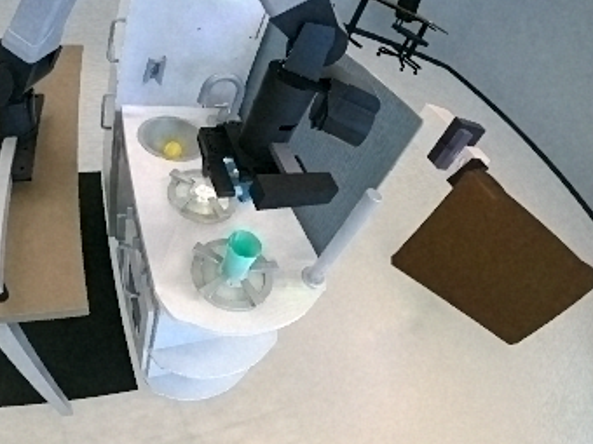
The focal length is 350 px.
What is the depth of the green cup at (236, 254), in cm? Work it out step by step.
True size ≈ 7.3 cm
Opposite edges: (223, 273), (252, 234)
Size in the image = sqrt((252 - 223)^2 + (273 - 234)^2) = 49 px
Distance = focal length * true size / size in the image = 350 * 7.3 / 49 = 52.1 cm
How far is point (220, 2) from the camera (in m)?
0.65
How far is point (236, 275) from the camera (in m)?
0.52
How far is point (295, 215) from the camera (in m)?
0.69
